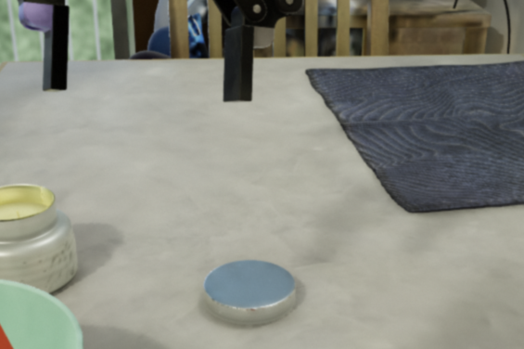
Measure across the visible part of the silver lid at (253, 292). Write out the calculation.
True size ≈ 6.2 cm
Edge pixels: (204, 292), (294, 292)
Size in the image = 294 − 204 = 90 px
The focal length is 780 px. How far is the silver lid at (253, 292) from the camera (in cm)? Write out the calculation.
Depth = focal length × true size ÷ size in the image = 780 × 6.2 ÷ 90 = 53.7 cm
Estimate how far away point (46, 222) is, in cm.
54.0
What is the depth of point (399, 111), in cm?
89.9
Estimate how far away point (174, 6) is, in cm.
141.2
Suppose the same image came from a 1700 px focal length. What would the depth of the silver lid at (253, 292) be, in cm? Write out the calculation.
Depth = focal length × true size ÷ size in the image = 1700 × 6.2 ÷ 90 = 117.1 cm
